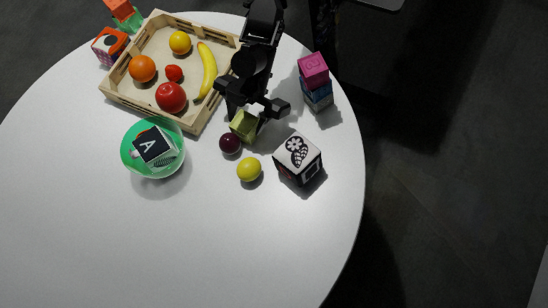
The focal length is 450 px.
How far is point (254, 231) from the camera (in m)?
1.016
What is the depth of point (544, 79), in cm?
184.8
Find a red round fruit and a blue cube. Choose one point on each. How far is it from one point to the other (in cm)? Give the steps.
Red round fruit: at (175, 95), depth ≈ 112.2 cm
Blue cube: at (314, 94), depth ≈ 103.3 cm
Offset across the image ≈ 33.5 cm
Depth offset = 112.2 - 103.3 = 8.9 cm
Distance = √(offset across the image² + depth offset²) = √(33.5² + 8.9²) = 34.7 cm
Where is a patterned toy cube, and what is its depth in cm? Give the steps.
Position in the image: (113, 48)
Opposite edges: (97, 36), (121, 53)
Span in the image = √((121 - 97)² + (53 - 36)²) = 29 px
Physical span ≈ 7.9 cm
Distance = focal length · physical span / span in the image = 450 · 7.9 / 29 = 122.6 cm
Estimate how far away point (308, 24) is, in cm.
216.0
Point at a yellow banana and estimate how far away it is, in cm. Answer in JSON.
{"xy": [208, 70], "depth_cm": 116.8}
